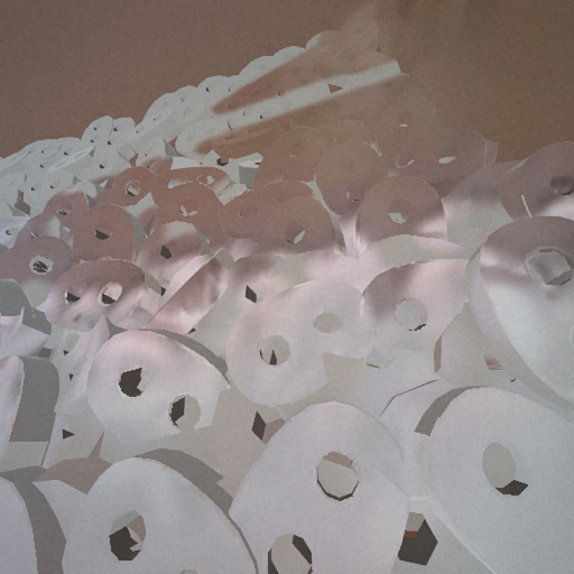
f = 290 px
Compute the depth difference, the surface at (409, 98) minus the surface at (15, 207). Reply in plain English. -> I'd say -27mm.
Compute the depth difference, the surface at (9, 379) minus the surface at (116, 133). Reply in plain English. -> I'd say -75mm.
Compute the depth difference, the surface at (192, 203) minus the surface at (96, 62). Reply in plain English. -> I'd say -42mm.
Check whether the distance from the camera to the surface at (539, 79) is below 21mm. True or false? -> false
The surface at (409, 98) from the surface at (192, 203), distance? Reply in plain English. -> Around 62mm, point to point.
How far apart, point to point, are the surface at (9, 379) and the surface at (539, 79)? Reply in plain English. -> The distance is about 102mm.
